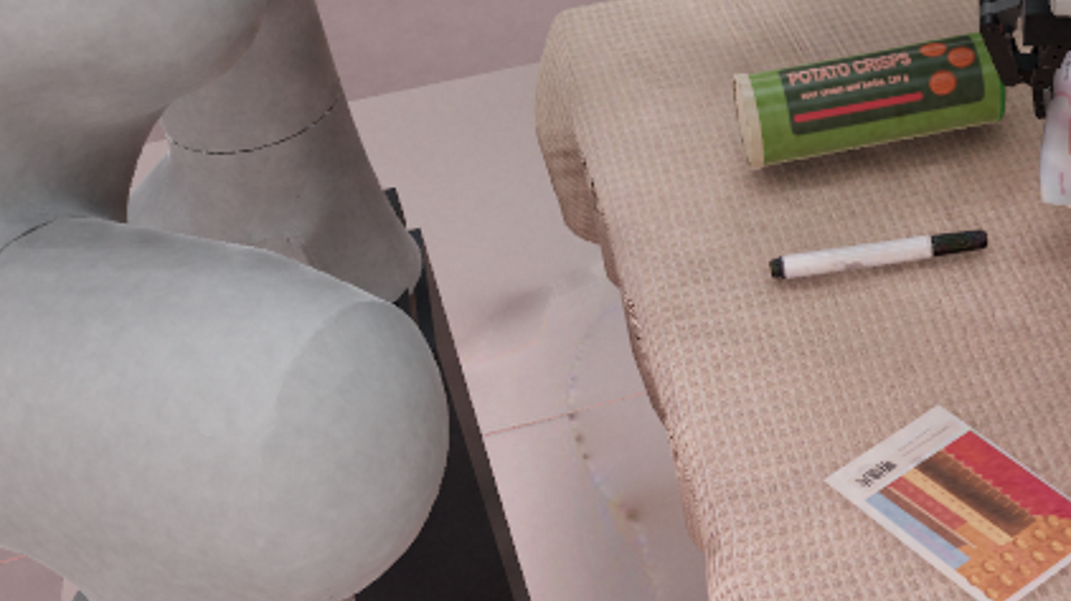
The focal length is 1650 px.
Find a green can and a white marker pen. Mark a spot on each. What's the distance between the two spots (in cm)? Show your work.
Green can: pixel (818, 122), depth: about 115.1 cm
White marker pen: pixel (826, 259), depth: about 109.1 cm
Offset in the image plane: about 10.5 cm
Depth offset = 115.1 - 109.1 = 6.0 cm
Straight-line distance = sqrt(offset in the image plane^2 + depth offset^2) = sqrt(10.5^2 + 6.0^2) = 12.1 cm
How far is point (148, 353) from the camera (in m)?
0.46
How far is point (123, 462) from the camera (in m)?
0.46
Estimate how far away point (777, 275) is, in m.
1.09
